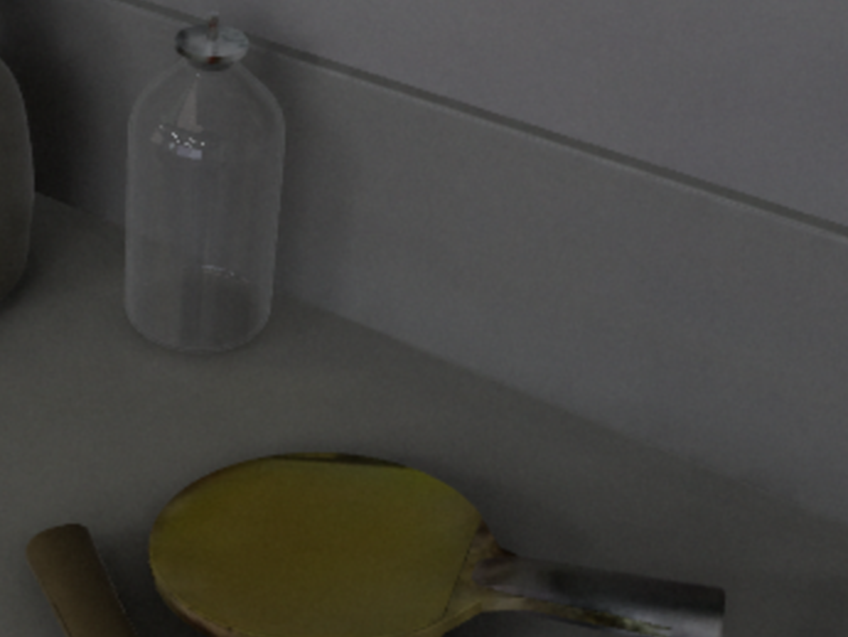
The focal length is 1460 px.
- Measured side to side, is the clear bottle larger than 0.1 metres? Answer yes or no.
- no
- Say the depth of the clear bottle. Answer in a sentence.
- From the lens, the clear bottle is about 0.741 metres away.
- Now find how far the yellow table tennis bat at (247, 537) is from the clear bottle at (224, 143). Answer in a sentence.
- A string stretched from the clear bottle at (224, 143) to the yellow table tennis bat at (247, 537) would measure 0.196 metres.
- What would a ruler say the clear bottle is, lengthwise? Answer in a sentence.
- The span of the clear bottle along its longest direction is 0.189 metres.
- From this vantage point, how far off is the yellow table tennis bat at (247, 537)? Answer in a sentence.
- Judging by eye, the yellow table tennis bat at (247, 537) is 0.662 metres from the camera.
